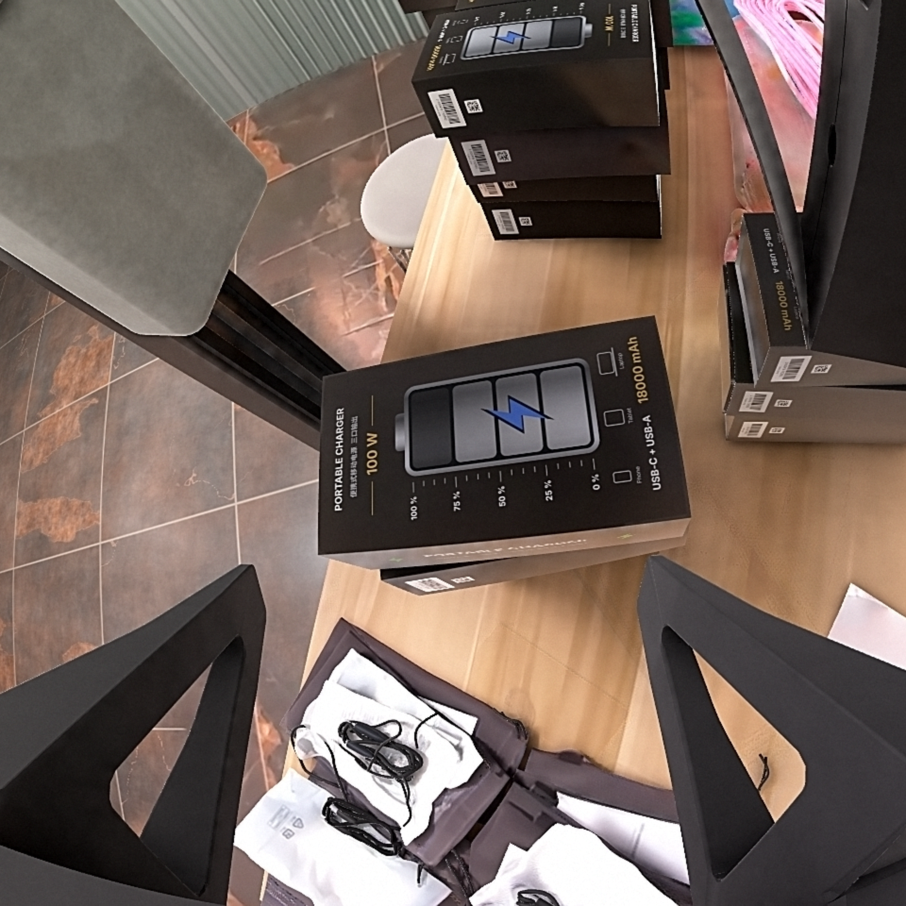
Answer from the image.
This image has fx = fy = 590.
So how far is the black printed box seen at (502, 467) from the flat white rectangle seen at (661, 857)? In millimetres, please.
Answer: about 356 millimetres
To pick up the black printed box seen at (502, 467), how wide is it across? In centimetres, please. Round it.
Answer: about 11 centimetres
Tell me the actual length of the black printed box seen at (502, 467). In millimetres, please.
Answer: about 179 millimetres
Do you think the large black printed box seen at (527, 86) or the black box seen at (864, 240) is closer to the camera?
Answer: the black box
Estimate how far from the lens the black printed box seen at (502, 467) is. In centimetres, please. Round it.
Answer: about 27 centimetres
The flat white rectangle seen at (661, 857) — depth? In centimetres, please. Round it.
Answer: about 36 centimetres
